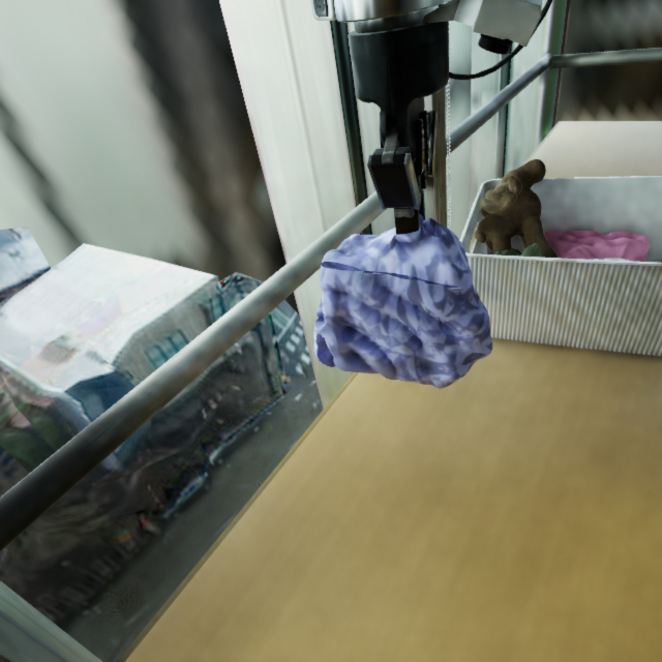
The purple patterned cloth at (381, 296) — how wide is it in reality in millimetres?
160 mm
For the brown plush animal and the purple patterned cloth at (381, 296), whose distance to the camera is larger?
the brown plush animal
